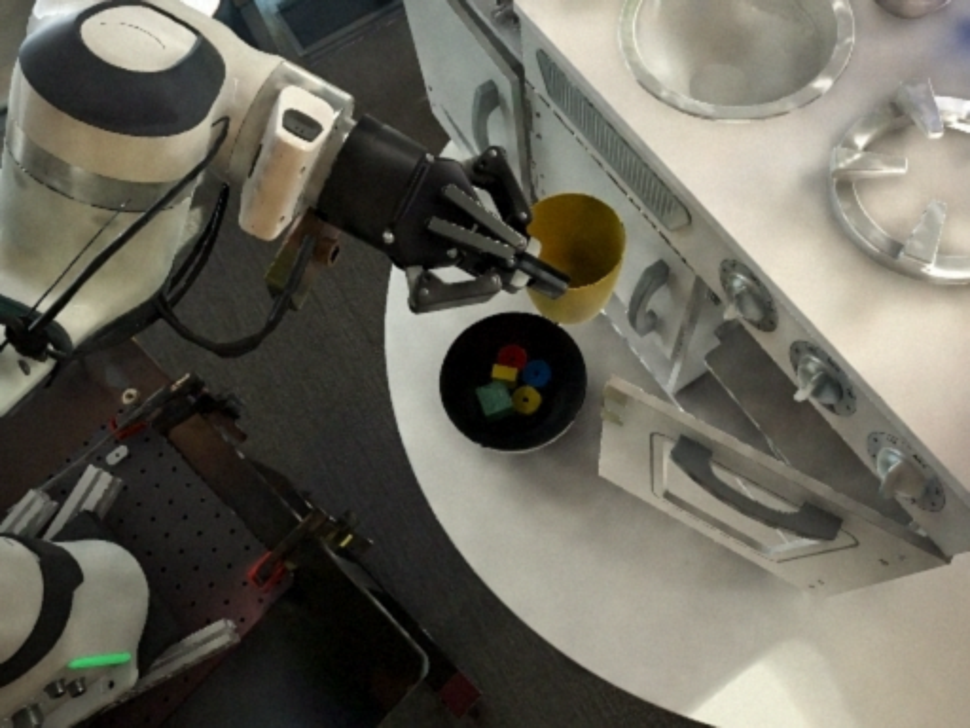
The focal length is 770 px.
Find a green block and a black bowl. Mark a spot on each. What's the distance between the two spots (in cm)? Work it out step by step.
Green block: pixel (493, 402), depth ≈ 91.5 cm
Black bowl: pixel (463, 357), depth ≈ 94.2 cm
Difference in the image plane ≈ 6.6 cm
Depth difference = 94.2 − 91.5 = 2.7 cm
Total distance = √(difference in the image plane² + depth difference²) = √(6.6² + 2.7²) = 7.1 cm
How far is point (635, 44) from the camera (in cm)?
56.1
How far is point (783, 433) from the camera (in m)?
0.683
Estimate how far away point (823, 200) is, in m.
0.501
